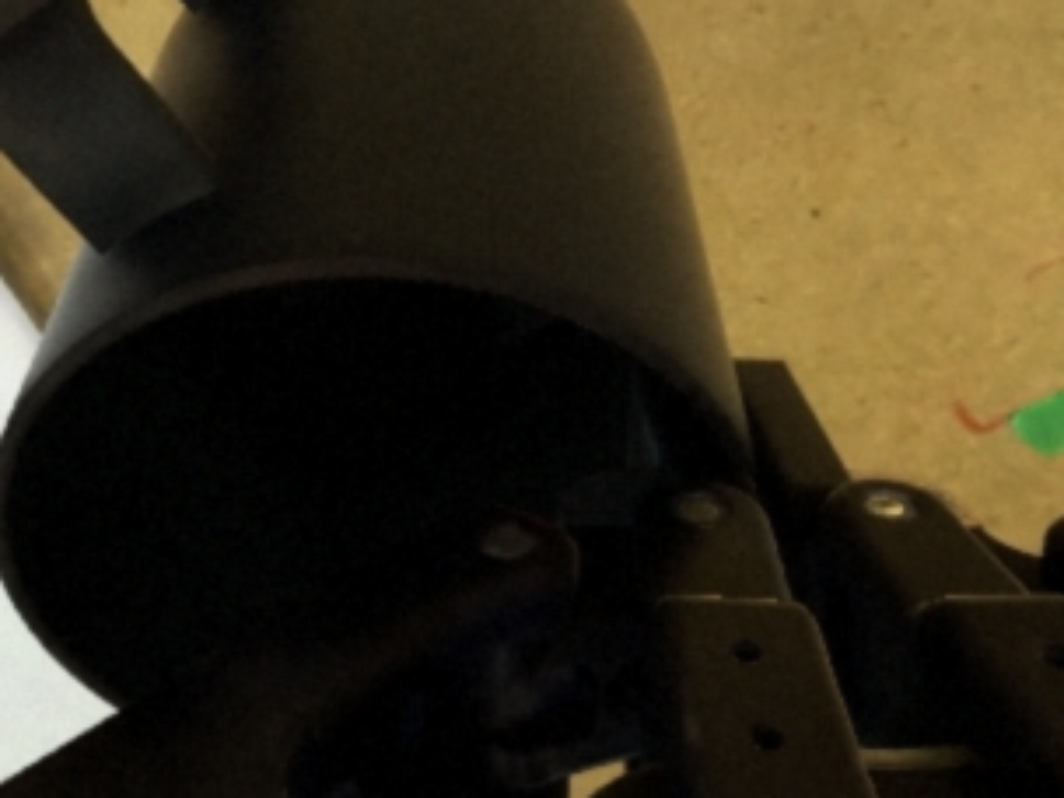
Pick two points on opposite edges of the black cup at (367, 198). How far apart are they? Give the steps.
True size ≈ 7.6 cm
Opposite edges: (67, 274), (675, 122)
Size in the image = √((675 − 67)² + (274 − 122)²) = 627 px
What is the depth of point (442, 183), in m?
0.132
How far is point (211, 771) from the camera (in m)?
0.089
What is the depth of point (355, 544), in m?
0.196
